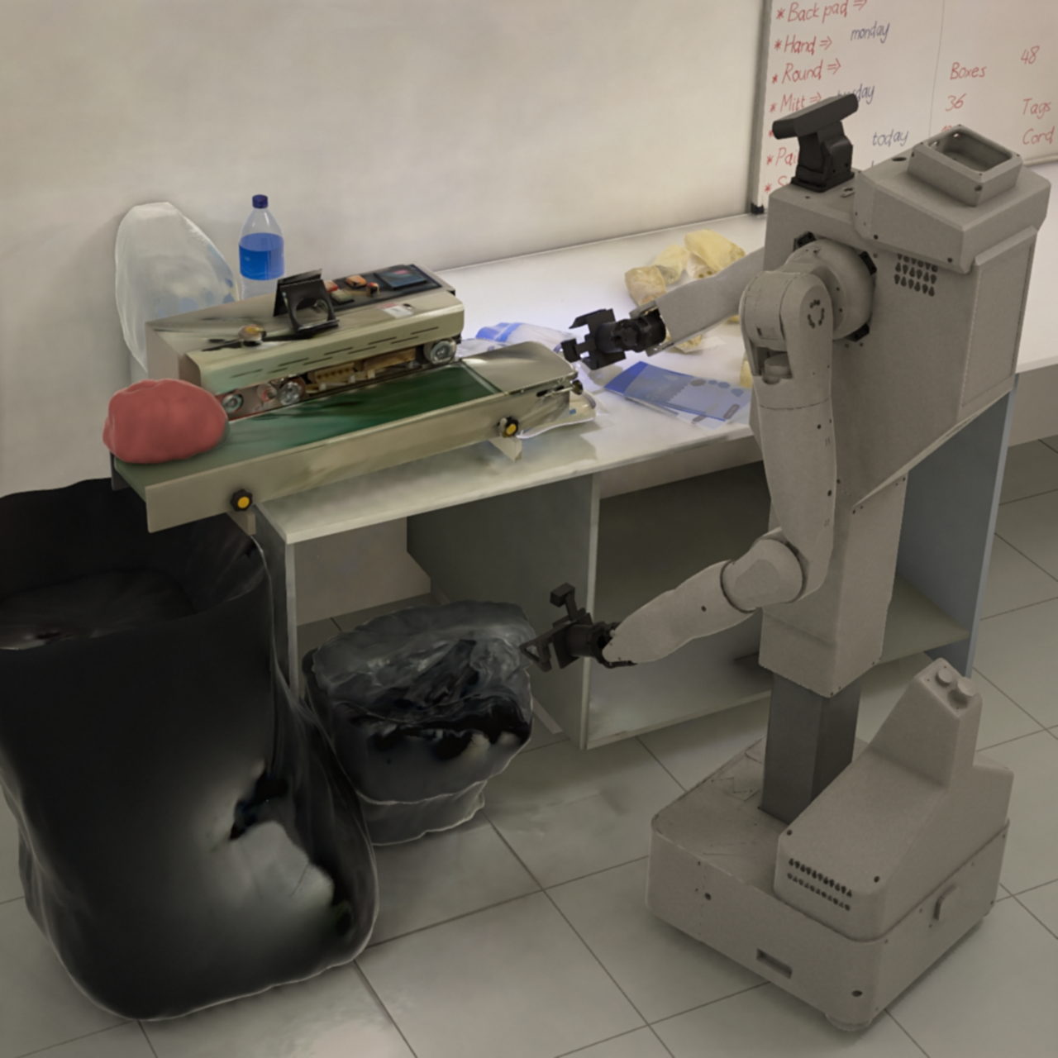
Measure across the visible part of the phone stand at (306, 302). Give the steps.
Physical span ≈ 10.1 cm
Edge pixels: (273, 311), (328, 297)
Span in pixels = √((328 - 273)² + (311 - 297)²) = 57 px
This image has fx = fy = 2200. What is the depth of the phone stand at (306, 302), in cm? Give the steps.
Depth = focal length × physical span / span in pixels = 2200 × 10.1 / 57 = 389.8 cm
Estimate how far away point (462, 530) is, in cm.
469.5
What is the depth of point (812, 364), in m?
3.352
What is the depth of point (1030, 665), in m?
4.919
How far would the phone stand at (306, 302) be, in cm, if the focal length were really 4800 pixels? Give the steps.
Depth = focal length × physical span / span in pixels = 4800 × 10.1 / 57 = 850.5 cm
